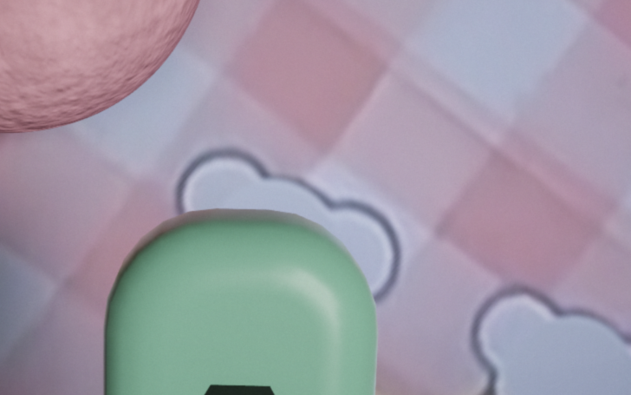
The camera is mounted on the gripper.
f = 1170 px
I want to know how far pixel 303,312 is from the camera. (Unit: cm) 10.2 cm
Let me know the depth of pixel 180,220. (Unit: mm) 106 mm
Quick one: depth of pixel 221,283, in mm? 101 mm
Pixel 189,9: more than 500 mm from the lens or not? no
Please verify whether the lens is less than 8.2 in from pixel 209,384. yes
